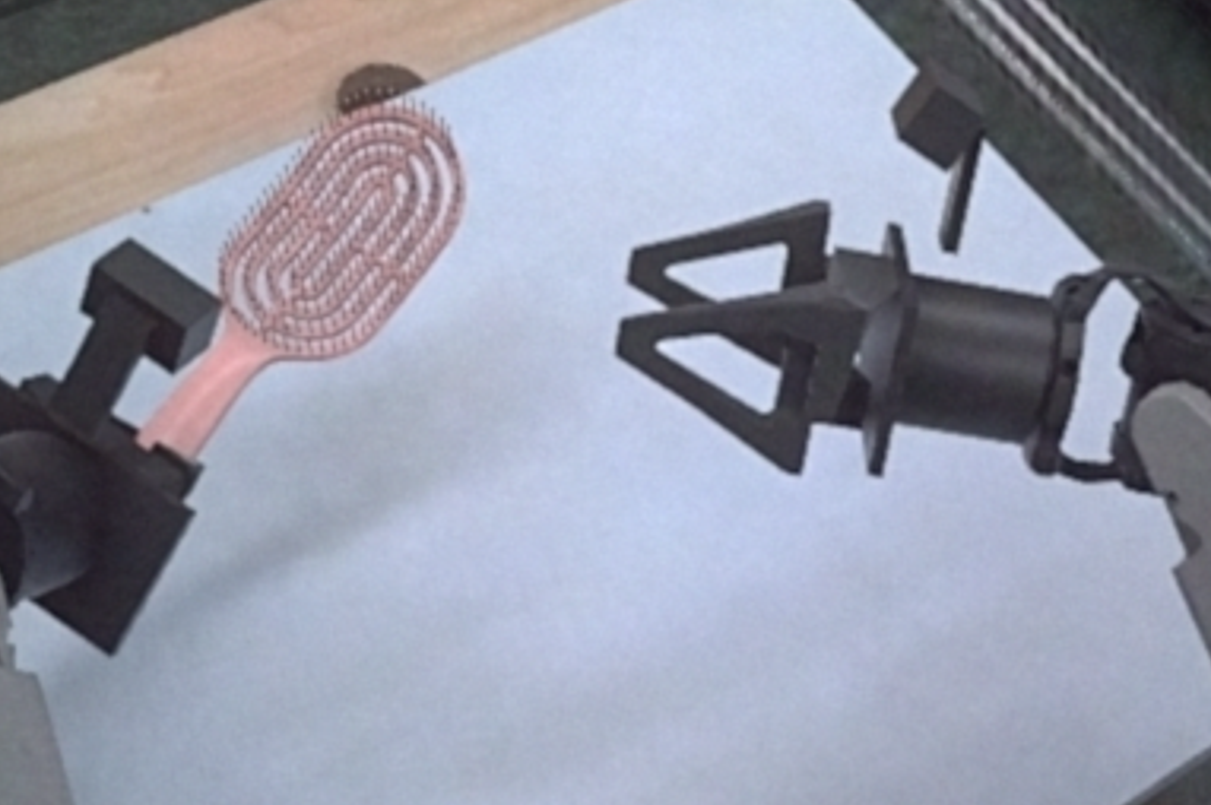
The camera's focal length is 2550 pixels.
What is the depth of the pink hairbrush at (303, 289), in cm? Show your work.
Physical size ≈ 7.1 cm
Endpoints: (237, 237), (368, 341)
Size in the image = sqrt((368 - 237)^2 + (341 - 237)^2) = 167 px
Distance = focal length * physical size / size in the image = 2550 * 7.1 / 167 = 108.4 cm
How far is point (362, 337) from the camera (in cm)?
104.5
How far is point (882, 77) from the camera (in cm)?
132.6
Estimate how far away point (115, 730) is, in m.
1.051
